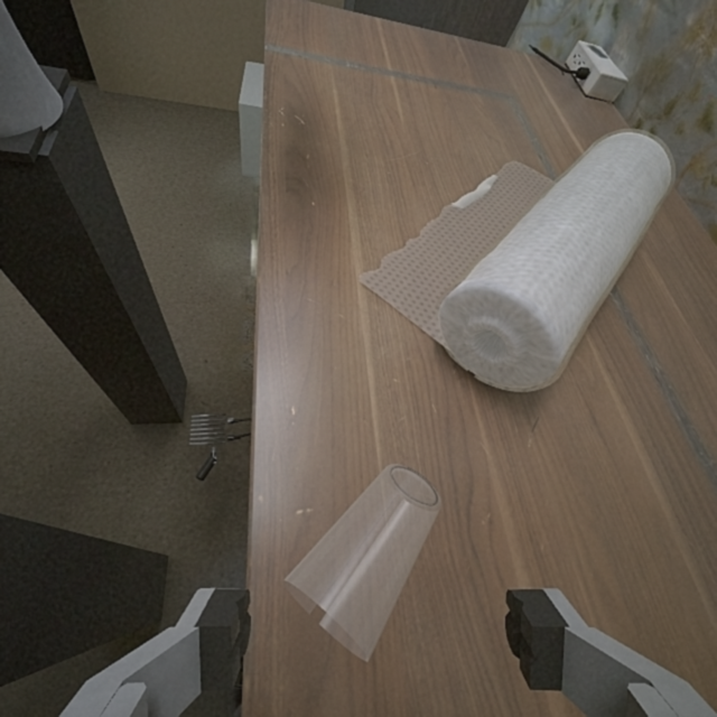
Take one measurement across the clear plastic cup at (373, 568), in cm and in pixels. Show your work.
True size: about 12.4 cm
Endpoints: (321, 626), (439, 495)
Size in the image = sqrt((439 - 321)^2 + (626 - 495)^2) = 176 px
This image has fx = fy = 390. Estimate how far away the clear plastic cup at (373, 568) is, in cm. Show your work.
Depth = focal length * true size / size in the image = 390 * 12.4 / 176 = 27.5 cm
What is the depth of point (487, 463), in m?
0.362
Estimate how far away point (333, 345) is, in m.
0.389
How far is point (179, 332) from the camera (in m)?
1.317
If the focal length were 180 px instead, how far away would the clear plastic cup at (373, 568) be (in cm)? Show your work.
Depth = focal length * true size / size in the image = 180 * 12.4 / 176 = 12.7 cm
